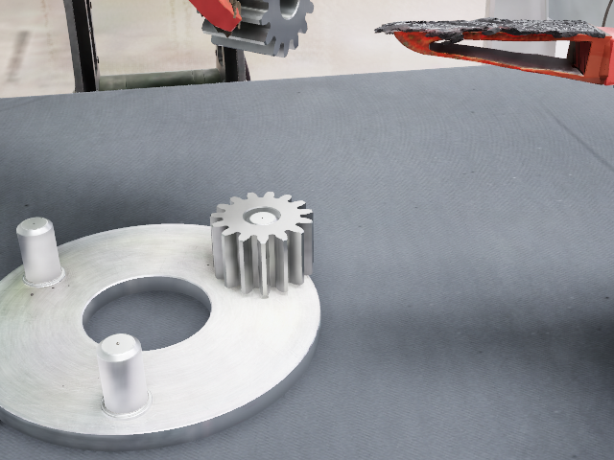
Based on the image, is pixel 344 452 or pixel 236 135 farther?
pixel 236 135

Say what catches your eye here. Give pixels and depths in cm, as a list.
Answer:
- silver carrier plate [49,381]: 30.2 cm

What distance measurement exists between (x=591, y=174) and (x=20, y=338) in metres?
0.30

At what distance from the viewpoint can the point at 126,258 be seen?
0.37m

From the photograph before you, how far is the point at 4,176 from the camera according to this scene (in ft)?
1.50

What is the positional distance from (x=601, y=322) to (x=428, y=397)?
86 millimetres

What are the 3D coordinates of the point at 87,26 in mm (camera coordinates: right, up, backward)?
(-208, 193, -812)

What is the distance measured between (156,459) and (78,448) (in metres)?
0.03

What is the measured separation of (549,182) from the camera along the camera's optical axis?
1.471ft

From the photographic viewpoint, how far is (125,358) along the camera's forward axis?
275 millimetres

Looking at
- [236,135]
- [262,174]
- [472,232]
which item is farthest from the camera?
[236,135]

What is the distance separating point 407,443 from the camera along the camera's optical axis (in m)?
0.29

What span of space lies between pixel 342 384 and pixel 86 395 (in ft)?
0.30

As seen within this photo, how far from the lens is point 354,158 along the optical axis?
0.47m

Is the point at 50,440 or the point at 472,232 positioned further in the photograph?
the point at 472,232

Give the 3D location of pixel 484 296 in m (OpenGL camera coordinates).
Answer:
(0.075, -0.028, -0.359)

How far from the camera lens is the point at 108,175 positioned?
0.46 metres

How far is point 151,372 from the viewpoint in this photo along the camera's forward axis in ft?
1.00
